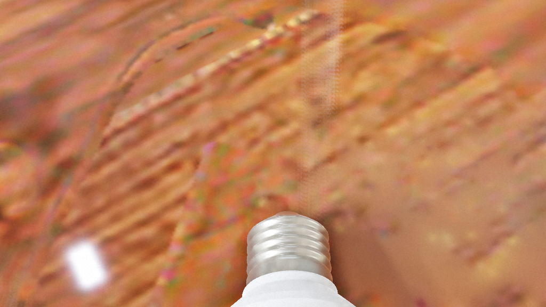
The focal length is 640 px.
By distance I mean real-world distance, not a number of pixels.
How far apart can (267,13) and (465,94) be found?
8.3cm

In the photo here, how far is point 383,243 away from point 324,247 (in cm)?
3.1

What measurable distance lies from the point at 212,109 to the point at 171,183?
3.2 cm

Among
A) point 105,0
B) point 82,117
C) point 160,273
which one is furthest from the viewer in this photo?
point 105,0

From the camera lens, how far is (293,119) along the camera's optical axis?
0.782 ft

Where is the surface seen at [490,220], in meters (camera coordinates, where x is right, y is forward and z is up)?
(0.075, 0.221, -0.023)

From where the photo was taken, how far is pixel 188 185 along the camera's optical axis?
22.8 cm

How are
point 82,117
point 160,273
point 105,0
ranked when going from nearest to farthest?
point 160,273, point 82,117, point 105,0

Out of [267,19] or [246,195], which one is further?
[267,19]

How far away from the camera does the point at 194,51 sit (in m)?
0.251

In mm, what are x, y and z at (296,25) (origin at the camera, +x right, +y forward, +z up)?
(9, 255, 51)

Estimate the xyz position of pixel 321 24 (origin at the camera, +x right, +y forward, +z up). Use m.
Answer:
(0.019, 0.255, 0.051)

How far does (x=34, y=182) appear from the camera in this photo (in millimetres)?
230

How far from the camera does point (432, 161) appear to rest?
230 millimetres

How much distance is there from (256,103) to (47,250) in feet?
0.296

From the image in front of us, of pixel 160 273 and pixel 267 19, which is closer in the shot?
pixel 160 273

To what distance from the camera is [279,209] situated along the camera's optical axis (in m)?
0.224

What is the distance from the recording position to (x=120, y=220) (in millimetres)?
224

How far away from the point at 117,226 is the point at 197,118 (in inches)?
1.93

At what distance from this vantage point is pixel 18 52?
0.830ft

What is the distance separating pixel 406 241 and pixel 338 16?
3.73 inches

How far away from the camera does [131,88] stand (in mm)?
245

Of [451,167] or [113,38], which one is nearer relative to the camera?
[451,167]
